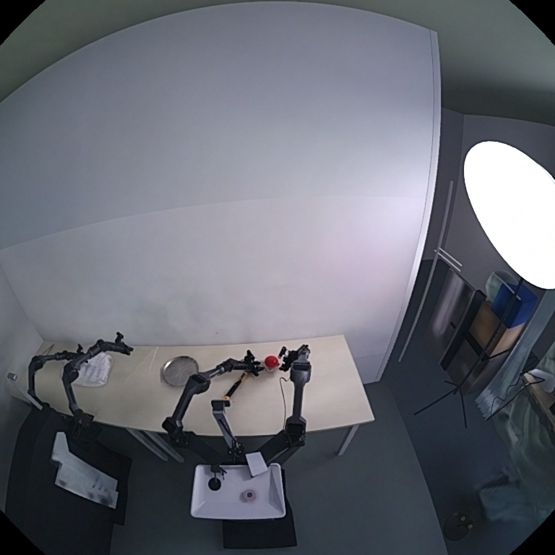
<question>Length of the straight line joining the silver metal plate at x=181, y=375 and the point at x=41, y=230? No need to be exact.</question>
<answer>139 cm</answer>
<question>Is the distance from the camera to the point at x=181, y=113 greater than the distance to the silver metal plate at x=181, y=375?</question>
<answer>no</answer>
<question>How far is the point at x=102, y=196 from where the picture was taken? No need to be exact.</question>
<answer>108 cm</answer>
